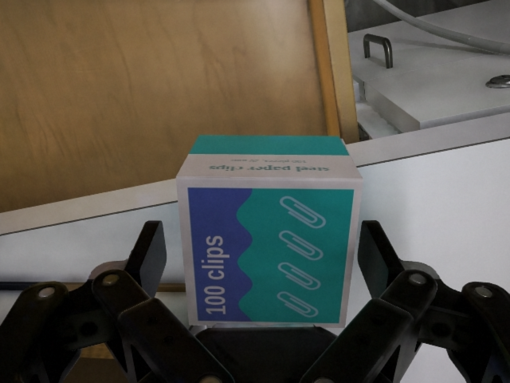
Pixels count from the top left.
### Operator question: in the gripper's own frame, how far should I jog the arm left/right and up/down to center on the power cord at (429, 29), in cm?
20.7 cm right, 6.4 cm up

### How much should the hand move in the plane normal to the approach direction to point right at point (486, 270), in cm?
13.2 cm right, 4.7 cm down

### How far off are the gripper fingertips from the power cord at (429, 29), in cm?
41.0 cm

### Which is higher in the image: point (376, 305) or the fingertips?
the fingertips

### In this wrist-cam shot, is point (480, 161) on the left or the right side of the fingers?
right

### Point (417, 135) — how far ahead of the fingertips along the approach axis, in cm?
5.8 cm

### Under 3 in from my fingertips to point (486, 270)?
no

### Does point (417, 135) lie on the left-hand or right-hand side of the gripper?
right

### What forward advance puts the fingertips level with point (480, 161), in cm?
2.7 cm

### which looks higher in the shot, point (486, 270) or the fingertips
the fingertips

